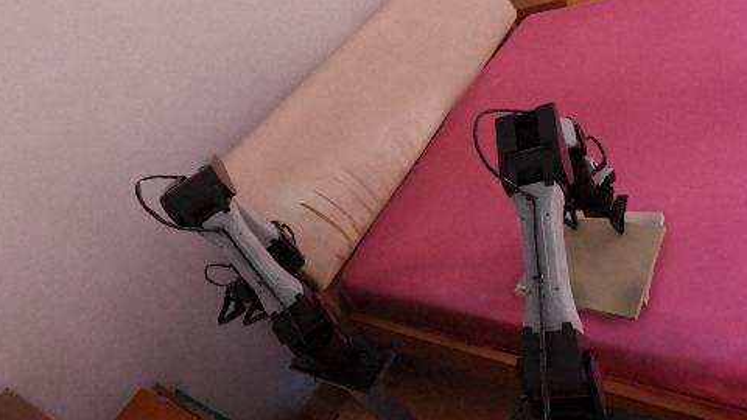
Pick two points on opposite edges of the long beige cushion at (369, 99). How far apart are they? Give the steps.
Actual span ≈ 44.1 cm
Edges: (328, 56), (421, 153)
Span in pixels = √((421 − 328)² + (153 − 56)²) = 134 px
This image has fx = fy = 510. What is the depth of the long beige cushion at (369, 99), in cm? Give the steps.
Depth = focal length × actual span ÷ span in pixels = 510 × 44.1 ÷ 134 = 167.8 cm
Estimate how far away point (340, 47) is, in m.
1.716
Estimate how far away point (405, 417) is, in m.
1.015
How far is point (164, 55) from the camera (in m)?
1.307
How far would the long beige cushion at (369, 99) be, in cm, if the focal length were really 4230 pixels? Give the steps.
Depth = focal length × actual span ÷ span in pixels = 4230 × 44.1 ÷ 134 = 1392.1 cm
